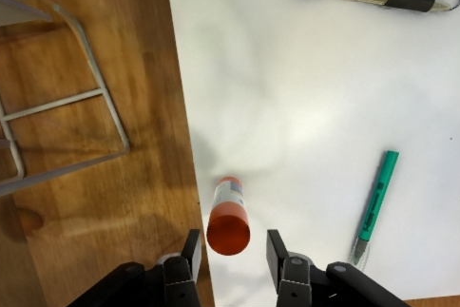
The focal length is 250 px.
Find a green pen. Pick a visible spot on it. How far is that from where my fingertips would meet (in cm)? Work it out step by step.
Where the fingertips would meet: pixel (234, 241), depth ~ 16.6 cm
Green pen: pixel (386, 164), depth ~ 23.7 cm
Ahead = object depth - fingertip depth = 23.7 - 16.6 = 7.1 cm
Right of the fingertips ~ 14.8 cm
Down from the fingertips ~ -5.4 cm
Total distance = sqrt(ahead**2 + right**2 + down**2) = sqrt(7.1**2 + 14.8**2 + (-5.4)**2) = 17.3 cm
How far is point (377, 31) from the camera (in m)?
0.221
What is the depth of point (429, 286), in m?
0.274
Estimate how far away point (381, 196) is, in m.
0.241
